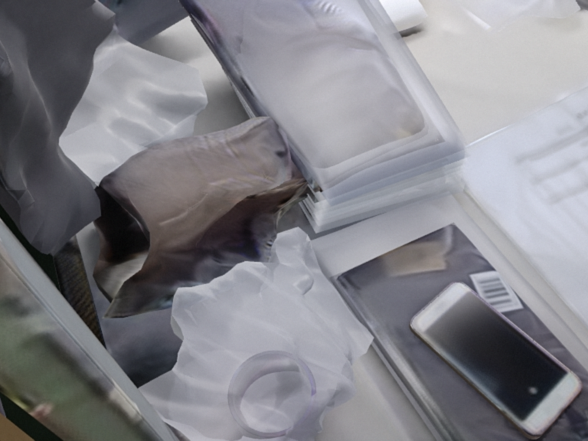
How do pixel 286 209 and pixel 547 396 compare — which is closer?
pixel 547 396

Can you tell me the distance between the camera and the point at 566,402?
21.33 inches

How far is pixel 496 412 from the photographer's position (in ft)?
1.794

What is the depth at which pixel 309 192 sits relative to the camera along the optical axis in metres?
0.659

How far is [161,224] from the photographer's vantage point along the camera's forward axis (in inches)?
24.36

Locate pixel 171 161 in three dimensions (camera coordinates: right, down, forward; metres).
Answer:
(-0.132, -0.063, 0.637)

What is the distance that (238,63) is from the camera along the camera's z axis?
65.2 centimetres

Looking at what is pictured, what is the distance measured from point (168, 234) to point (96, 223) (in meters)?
0.138

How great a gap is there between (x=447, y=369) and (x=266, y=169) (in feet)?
0.889

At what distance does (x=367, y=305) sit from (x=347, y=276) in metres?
0.044

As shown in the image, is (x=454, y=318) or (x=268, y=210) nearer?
(x=454, y=318)

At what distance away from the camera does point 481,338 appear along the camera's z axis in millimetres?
585

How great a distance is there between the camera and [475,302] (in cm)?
60.9

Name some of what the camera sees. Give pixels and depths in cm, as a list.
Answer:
- mobile phone [498,371]: 56.4 cm
- crumpled plastic wrap [237,335]: 51.6 cm

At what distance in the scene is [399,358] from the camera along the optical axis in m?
0.589

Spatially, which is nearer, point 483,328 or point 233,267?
point 483,328

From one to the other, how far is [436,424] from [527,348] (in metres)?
0.119

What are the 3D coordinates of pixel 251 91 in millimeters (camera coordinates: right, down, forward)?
(-46, -140, 639)
